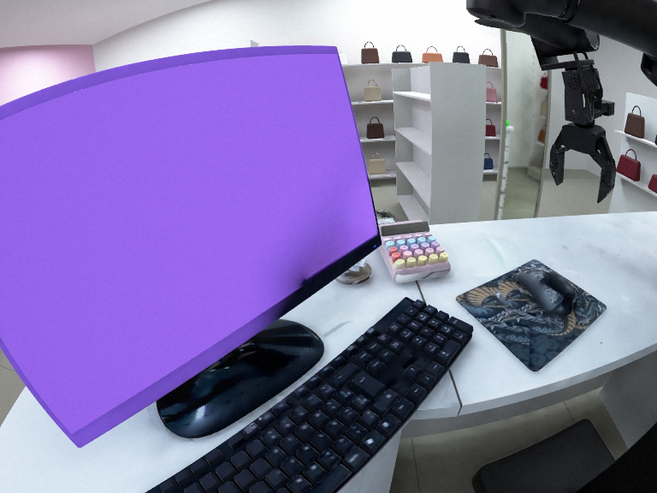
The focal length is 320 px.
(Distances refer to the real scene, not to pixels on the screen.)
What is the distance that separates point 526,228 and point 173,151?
740 mm

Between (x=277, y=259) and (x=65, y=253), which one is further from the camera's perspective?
(x=277, y=259)

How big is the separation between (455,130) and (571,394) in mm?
1718

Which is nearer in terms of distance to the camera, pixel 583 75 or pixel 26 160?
pixel 26 160

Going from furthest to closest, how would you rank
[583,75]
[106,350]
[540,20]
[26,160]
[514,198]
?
[514,198], [583,75], [540,20], [106,350], [26,160]

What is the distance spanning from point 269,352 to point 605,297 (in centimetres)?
57.7

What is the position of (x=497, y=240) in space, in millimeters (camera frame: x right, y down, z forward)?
(368, -14, 630)

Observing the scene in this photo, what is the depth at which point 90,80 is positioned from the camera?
178 millimetres

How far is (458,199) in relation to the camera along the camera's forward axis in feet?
7.076

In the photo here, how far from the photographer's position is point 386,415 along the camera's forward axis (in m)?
0.300

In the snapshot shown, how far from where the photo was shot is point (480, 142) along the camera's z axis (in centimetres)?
194.6

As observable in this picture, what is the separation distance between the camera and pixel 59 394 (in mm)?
177

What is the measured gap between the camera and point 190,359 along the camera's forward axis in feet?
0.877

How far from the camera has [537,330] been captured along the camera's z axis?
0.389 m

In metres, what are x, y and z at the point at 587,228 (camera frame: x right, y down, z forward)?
(0.661, -0.045, 0.629)

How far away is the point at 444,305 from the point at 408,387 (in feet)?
0.592

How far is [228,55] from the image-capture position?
261 mm
